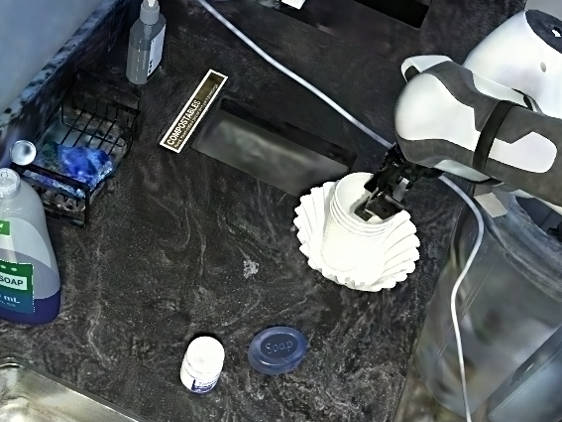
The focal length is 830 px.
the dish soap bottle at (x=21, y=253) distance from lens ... 0.893 m.
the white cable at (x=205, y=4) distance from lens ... 1.283 m.
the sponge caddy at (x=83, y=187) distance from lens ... 1.057 m.
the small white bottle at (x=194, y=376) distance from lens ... 0.989 m.
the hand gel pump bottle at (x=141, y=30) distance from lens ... 1.217 m.
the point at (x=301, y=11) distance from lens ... 1.480 m.
